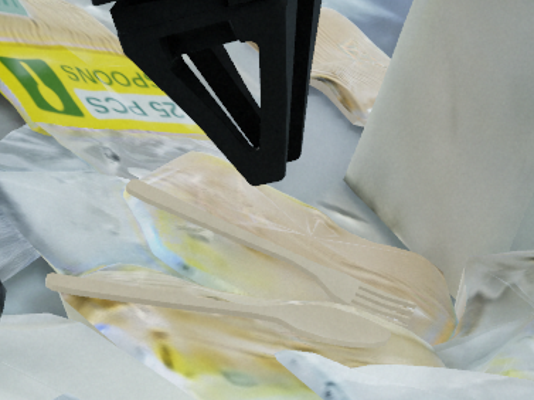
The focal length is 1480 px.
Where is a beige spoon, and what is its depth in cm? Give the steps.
Location: (344, 325)
Opposite edges: (61, 273), (390, 337)
Span in the image = √((390 − 61)² + (337 − 273)²) = 335 px
Physical span ≈ 12.5 cm
Distance from the camera = focal length × physical span / span in the image = 1480 × 12.5 / 335 = 55.2 cm
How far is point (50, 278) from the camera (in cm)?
52.8
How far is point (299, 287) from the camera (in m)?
0.605
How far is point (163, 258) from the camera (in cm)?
59.8
